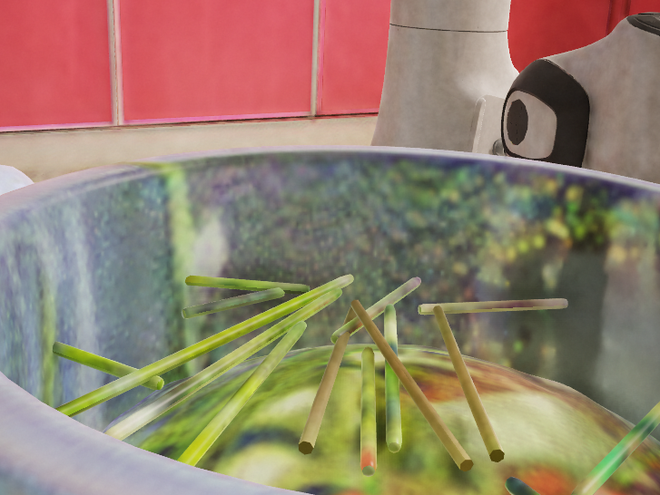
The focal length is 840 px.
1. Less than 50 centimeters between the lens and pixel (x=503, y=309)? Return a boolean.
True
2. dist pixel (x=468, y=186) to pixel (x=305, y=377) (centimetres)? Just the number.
11.3
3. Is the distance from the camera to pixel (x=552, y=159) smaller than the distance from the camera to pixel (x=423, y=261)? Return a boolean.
False
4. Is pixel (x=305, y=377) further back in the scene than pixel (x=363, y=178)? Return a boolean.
False
